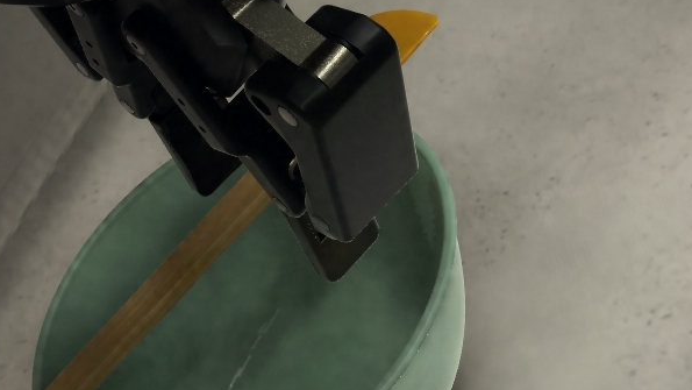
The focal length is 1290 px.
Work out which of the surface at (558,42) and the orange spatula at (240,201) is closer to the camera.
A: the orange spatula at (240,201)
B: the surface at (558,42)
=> A
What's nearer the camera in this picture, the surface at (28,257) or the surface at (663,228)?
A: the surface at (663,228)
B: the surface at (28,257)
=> A
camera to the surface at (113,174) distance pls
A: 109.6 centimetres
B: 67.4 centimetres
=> B
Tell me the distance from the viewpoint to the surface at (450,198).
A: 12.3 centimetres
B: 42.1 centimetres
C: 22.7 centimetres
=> B
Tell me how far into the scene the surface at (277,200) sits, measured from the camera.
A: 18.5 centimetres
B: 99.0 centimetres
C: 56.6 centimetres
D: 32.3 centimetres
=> D
